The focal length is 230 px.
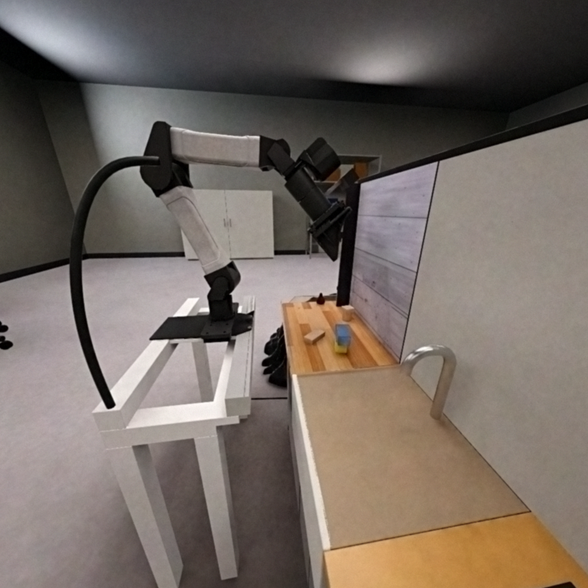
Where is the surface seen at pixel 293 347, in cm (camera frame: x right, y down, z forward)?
(0.3, 13.3, 56.0)

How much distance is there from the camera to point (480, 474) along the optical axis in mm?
288

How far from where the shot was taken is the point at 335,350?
539 mm

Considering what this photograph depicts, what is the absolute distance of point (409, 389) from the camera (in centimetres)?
42.7

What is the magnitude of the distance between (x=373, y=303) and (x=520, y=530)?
1.438ft

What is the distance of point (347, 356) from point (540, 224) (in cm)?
38.7

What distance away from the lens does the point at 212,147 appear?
0.472 meters

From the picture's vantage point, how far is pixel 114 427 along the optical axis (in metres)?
0.371

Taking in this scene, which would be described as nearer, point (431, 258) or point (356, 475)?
point (356, 475)

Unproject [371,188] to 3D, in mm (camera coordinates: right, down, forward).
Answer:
(208, -278, 598)

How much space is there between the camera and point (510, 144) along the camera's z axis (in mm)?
259

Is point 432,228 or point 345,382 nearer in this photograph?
point 432,228

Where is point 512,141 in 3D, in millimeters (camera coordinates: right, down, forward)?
(251, -174, 257)

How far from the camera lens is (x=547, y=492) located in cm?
23.6

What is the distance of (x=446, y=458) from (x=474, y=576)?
11.5 cm

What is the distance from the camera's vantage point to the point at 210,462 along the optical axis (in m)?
0.425

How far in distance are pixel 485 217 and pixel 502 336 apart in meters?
0.153

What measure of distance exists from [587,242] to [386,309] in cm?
35.8

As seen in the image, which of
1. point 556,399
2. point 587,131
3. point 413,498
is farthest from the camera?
point 413,498

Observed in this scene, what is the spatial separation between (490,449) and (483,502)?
6.5cm

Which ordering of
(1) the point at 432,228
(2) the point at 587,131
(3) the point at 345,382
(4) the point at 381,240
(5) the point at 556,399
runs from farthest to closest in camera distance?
(4) the point at 381,240 → (3) the point at 345,382 → (1) the point at 432,228 → (5) the point at 556,399 → (2) the point at 587,131

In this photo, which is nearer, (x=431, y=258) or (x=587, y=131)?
(x=587, y=131)

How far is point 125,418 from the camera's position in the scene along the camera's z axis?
37.4cm
